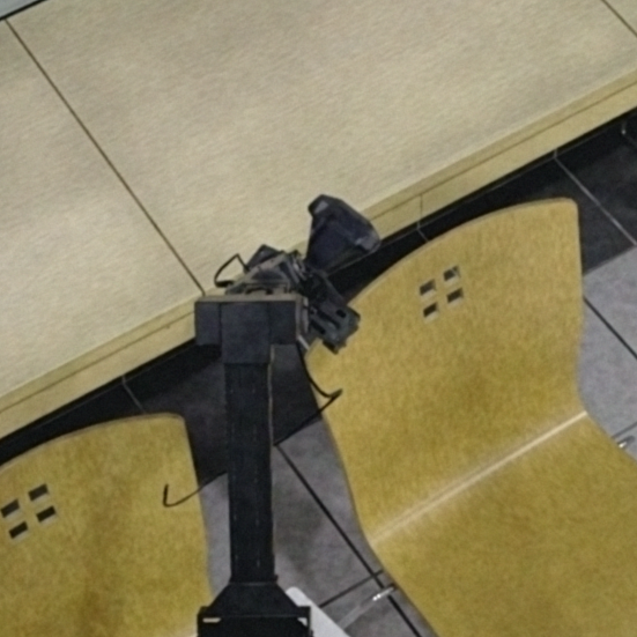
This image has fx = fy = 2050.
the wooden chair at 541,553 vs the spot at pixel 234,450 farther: the wooden chair at 541,553
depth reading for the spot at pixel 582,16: 2.94m
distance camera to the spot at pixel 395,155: 2.80m
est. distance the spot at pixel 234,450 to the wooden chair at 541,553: 0.98m
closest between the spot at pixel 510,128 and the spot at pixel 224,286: the spot at pixel 224,286
